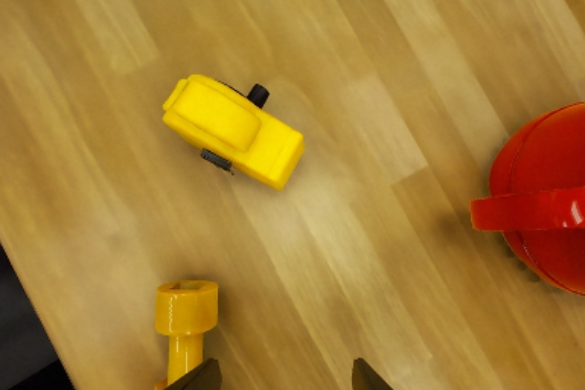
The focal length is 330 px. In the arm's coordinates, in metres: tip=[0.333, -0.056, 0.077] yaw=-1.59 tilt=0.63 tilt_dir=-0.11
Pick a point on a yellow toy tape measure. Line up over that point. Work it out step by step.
Yellow toy tape measure: pixel (218, 137)
Spot straight below the gripper: (285, 303)
Error right in the image ≈ -0.030 m
Error up in the image ≈ 0.080 m
Image right, in the arm's axes = (cos(yaw), sin(yaw)) = (cos(-1.59), sin(-1.59)) = (-0.019, -1.000)
Image up, in the arm's axes = (-sin(yaw), cos(yaw)) = (1.000, -0.019)
Move = error right × image right + error up × image up = -0.030 × (-0.019, -1.000) + 0.080 × (1.000, -0.019) = (0.081, 0.028) m
Target = tip + move = (0.333, -0.056) + (0.081, 0.028) = (0.414, -0.028) m
Length of the move = √(0.081² + 0.028²) = 0.086 m
Lined up before moving (within 0.02 m)? 0.086 ≥ 0.02, so no
